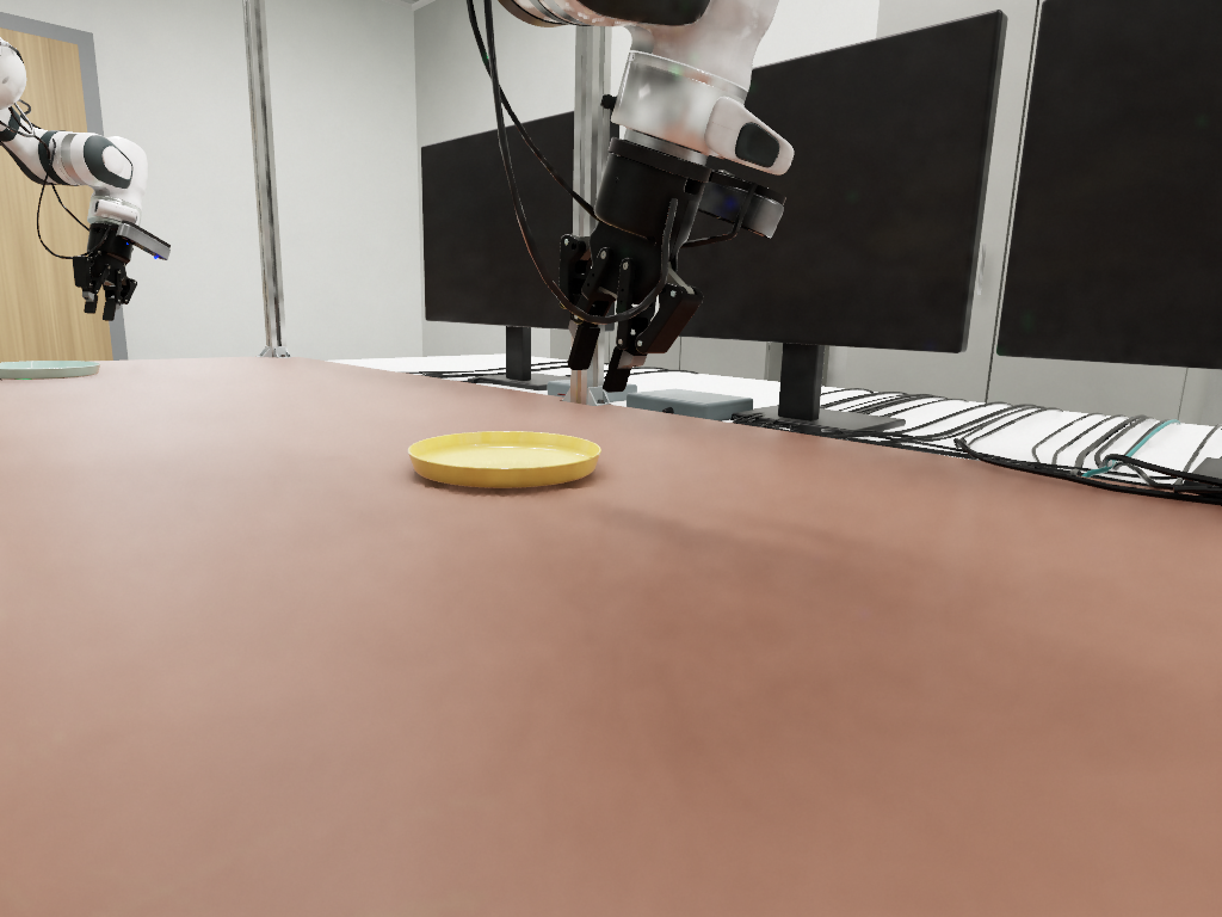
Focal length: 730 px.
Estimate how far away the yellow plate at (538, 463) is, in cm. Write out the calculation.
Physical span ≈ 16.8 cm
Edge pixels: (410, 459), (597, 459)
Span in pixels = 597 - 410 = 187 px
Distance from the camera = focal length * physical span / span in pixels = 730 * 16.8 / 187 = 65.6 cm
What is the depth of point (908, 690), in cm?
31.4
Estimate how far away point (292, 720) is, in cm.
28.0
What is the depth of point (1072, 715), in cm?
29.7
